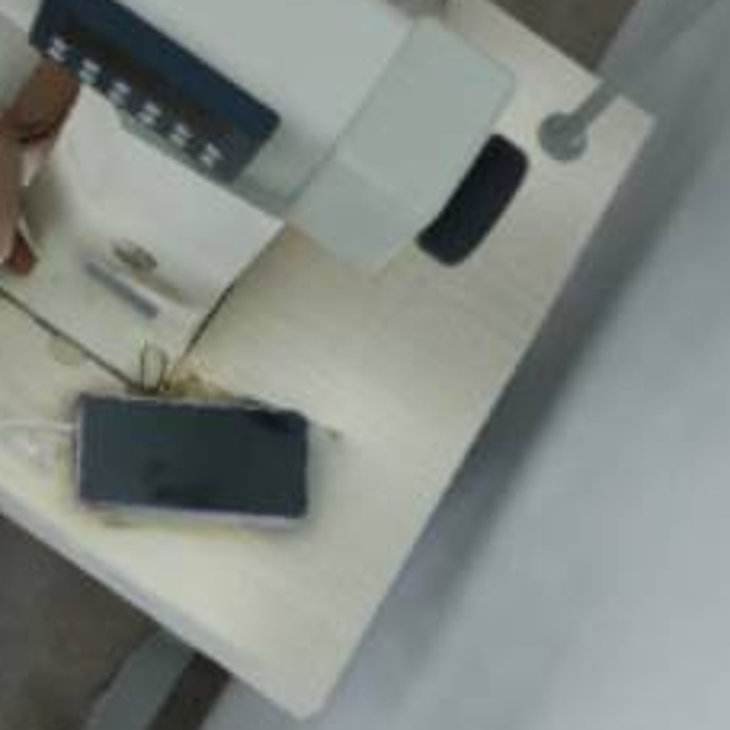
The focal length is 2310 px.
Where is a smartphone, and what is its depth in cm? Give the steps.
Pixel: (212, 478)
Endpoints: (74, 452), (309, 465)
Apparent span = √((309 - 74)² + (465 - 452)²) = 235 px
Actual span ≈ 16.2 cm
Depth = focal length × actual span / apparent span = 2310 × 16.2 / 235 = 159.2 cm
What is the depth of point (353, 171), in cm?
120.3
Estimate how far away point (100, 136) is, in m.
1.337
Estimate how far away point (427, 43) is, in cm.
123.0
